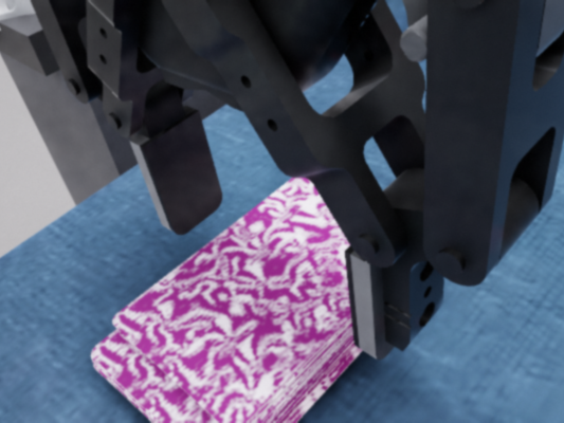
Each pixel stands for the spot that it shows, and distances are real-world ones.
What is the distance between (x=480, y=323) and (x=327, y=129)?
0.10 m

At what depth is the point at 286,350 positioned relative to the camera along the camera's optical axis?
15.8 centimetres

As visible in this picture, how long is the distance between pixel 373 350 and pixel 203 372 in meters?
0.05

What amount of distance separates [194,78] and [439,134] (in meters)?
0.06

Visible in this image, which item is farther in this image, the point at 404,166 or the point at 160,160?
the point at 160,160

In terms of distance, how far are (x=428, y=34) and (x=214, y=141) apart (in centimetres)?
19.6

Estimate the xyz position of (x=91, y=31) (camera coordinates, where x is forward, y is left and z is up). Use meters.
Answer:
(0.135, 0.044, 0.042)

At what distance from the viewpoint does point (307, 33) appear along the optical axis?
0.10m

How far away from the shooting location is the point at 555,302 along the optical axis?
0.580ft

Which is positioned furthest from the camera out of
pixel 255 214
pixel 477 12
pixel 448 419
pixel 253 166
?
pixel 253 166

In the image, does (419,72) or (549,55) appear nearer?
(549,55)

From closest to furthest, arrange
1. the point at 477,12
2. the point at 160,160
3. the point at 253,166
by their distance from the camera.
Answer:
the point at 477,12 < the point at 160,160 < the point at 253,166

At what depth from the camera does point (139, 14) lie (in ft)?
0.41

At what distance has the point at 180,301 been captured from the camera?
0.582 feet

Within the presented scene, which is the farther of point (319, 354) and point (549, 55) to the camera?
point (319, 354)

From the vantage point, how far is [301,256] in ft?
0.60

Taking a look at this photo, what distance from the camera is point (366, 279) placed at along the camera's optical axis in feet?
0.42

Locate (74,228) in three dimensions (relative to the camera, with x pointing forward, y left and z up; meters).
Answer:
(0.237, 0.084, -0.007)

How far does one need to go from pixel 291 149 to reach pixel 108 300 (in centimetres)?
12.2

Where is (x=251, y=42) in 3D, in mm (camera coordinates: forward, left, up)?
(100, 5, 28)

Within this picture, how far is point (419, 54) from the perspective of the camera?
8.2 cm

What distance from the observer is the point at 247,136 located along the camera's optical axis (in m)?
0.27
